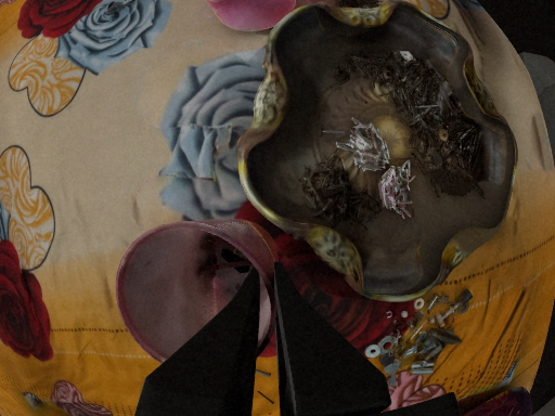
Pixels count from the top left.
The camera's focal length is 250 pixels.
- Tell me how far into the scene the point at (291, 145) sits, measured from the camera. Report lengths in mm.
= 257
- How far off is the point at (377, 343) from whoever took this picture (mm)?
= 267
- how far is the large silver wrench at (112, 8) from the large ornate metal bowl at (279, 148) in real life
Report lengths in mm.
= 373
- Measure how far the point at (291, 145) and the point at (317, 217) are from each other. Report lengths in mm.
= 78
